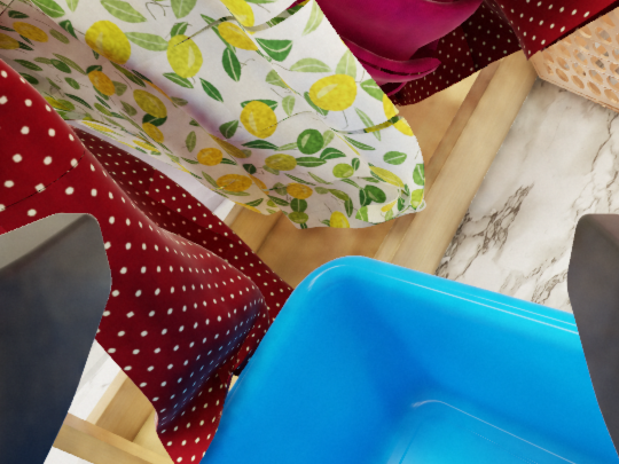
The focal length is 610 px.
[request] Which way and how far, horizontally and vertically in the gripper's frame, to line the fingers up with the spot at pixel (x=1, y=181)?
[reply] left: 12.1cm, then down: 5.0cm
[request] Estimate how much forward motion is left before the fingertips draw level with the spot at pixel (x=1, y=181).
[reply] about 12.6cm
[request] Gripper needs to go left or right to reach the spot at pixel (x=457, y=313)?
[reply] right
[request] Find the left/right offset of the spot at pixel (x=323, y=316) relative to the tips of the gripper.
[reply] left: 2.3cm
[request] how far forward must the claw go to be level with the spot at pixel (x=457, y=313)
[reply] about 17.6cm
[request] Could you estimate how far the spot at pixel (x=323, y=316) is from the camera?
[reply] about 37.0cm
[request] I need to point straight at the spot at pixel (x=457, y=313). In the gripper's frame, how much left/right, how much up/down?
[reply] right: 4.8cm, then down: 14.5cm
